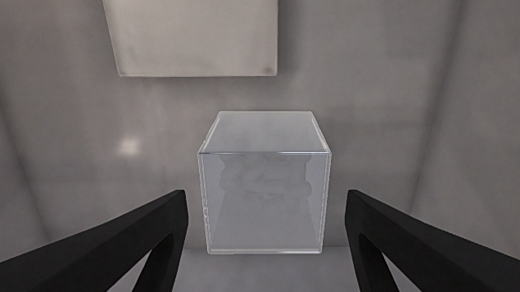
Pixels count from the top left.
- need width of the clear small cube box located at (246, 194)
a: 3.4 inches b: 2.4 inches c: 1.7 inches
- c
